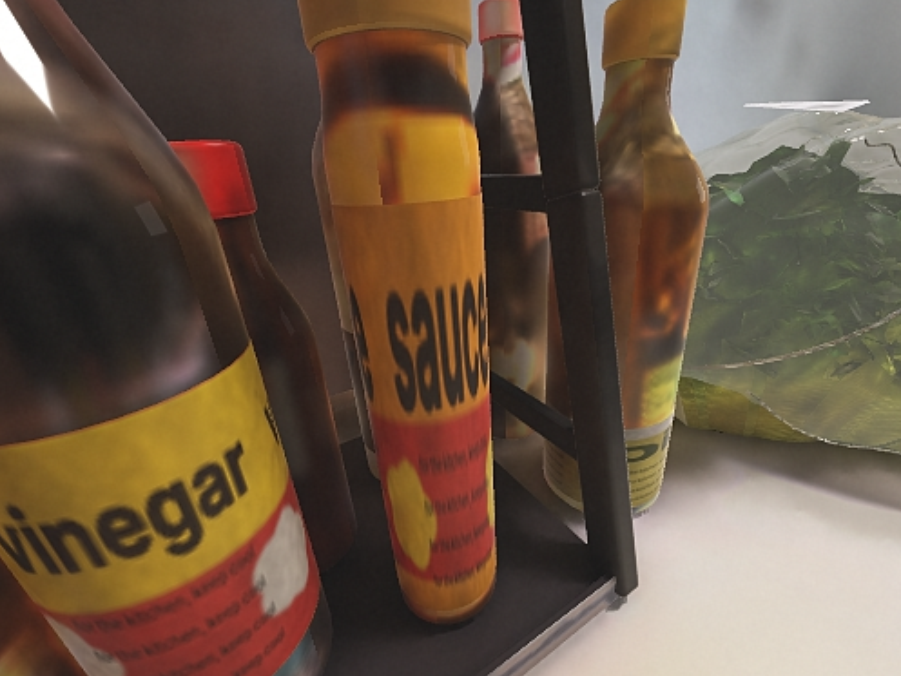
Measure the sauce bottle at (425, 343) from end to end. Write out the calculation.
True span ≈ 21.6 cm
Opposite edges: (385, 31), (461, 621)
Span in the image = sqrt((461 - 385)^2 + (621 - 31)^2) = 595 px
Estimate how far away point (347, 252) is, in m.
0.125
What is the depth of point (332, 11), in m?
0.098
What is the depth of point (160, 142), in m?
0.103
